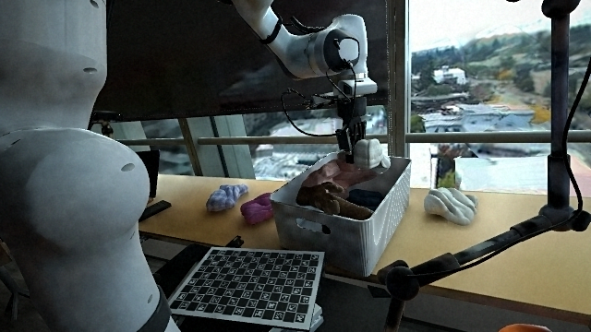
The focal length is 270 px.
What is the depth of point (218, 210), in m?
1.031
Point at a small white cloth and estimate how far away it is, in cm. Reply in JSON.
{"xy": [461, 207], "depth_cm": 78.9}
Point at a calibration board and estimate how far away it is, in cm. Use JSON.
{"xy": [240, 279], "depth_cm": 59.1}
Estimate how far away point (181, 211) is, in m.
1.080
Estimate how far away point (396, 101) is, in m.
0.939
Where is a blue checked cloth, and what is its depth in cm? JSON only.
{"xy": [228, 195], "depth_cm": 106.4}
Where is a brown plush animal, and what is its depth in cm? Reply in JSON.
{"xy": [305, 196], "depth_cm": 65.3}
